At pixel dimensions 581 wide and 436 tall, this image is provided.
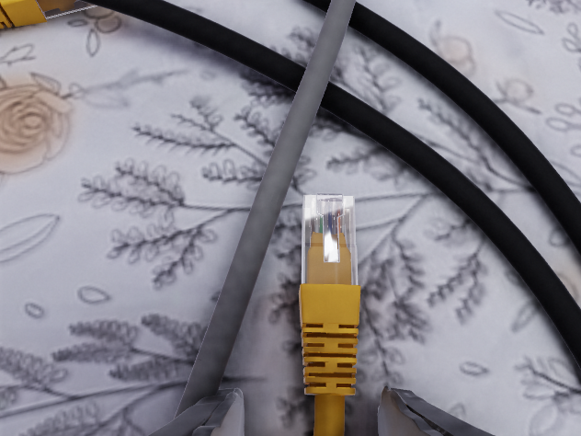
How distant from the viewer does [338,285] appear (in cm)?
10.8

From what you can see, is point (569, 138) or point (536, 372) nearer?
point (536, 372)

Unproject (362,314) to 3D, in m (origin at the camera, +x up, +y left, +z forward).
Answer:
(-0.022, -0.016, 0.116)

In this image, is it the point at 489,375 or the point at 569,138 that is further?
the point at 569,138

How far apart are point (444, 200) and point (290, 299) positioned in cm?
4.5

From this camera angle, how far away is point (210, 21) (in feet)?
0.418

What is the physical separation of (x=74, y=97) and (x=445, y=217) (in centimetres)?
10.0

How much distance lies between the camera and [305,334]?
0.107m

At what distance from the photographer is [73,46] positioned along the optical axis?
139 millimetres

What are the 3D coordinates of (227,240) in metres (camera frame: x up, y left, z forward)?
(-0.005, 0.015, 0.121)

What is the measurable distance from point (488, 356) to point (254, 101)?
3.32 inches

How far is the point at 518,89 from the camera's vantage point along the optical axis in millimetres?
137

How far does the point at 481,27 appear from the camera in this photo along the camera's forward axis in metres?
0.144

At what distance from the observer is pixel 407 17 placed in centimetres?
14.5

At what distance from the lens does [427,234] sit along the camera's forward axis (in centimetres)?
12.3

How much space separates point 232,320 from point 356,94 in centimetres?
7.1
